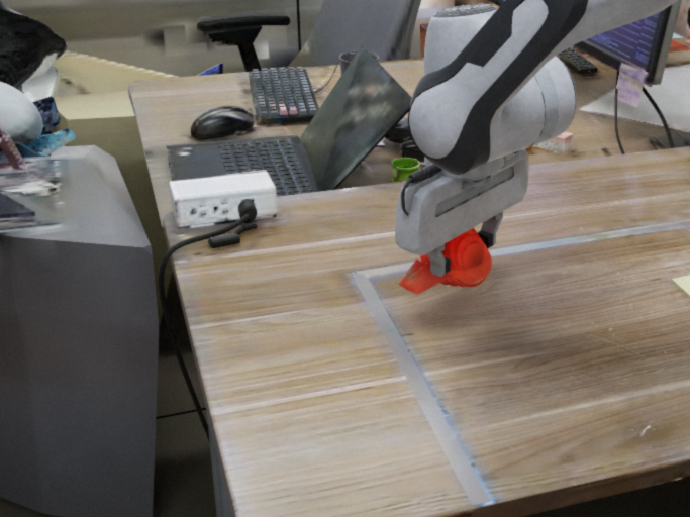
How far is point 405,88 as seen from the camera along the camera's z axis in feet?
7.118

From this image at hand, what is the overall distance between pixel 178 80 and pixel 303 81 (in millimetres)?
275

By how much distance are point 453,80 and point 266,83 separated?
1228 mm

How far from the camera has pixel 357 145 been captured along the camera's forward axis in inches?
64.83

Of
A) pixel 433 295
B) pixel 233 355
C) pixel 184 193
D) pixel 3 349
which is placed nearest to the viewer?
pixel 233 355

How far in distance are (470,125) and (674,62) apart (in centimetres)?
150.9

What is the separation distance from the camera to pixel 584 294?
129.0cm

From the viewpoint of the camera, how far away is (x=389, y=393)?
1.116m

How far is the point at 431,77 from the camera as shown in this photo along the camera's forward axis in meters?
0.983

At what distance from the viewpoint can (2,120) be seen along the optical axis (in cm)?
221.3

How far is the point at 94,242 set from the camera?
1.900m

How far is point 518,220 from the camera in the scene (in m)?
1.484

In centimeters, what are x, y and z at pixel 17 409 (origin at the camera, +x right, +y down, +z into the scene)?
(-63.4, 29.4, 214.2)

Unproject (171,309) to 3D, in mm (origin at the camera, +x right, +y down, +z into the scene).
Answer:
(-486, 143, 3038)

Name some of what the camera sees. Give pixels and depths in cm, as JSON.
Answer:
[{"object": "black keyboard", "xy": [273, 86], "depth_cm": 214.4}, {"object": "white power strip", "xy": [196, 193], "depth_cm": 147.7}]

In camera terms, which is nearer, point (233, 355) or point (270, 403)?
point (270, 403)

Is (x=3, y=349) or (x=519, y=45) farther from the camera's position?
(x=3, y=349)

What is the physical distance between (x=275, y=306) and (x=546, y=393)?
1.176 feet
